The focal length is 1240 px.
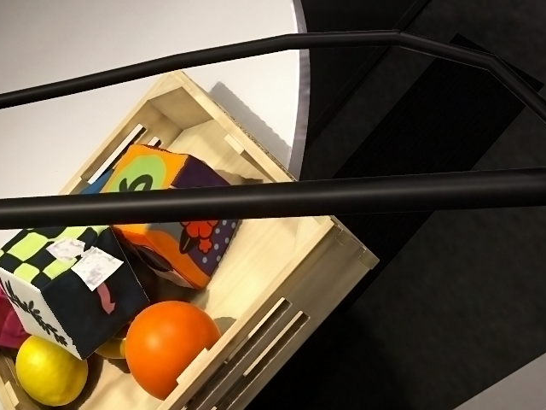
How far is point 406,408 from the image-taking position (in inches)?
68.68

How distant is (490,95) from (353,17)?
0.969 feet

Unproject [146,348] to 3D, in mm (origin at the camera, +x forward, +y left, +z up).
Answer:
(860, 87, -99)

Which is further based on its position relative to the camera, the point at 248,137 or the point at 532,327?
the point at 532,327

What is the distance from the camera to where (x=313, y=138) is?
2.186m

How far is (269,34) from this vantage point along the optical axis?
109.3cm

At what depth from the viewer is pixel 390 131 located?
2.063 m

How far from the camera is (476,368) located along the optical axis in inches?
67.03

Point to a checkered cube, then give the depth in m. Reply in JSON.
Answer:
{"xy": [90, 284], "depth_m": 0.881}

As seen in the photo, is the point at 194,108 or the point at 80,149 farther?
the point at 80,149

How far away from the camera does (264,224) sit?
953 mm

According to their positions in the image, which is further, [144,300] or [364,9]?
[364,9]

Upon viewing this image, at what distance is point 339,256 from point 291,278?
37 mm

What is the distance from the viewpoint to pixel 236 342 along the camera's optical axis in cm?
83.9

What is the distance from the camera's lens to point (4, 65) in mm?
1398

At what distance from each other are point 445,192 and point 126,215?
0.111 meters

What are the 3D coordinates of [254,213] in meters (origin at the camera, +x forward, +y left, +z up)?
(0.387, 0.006, -0.003)

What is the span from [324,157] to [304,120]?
112.7 centimetres
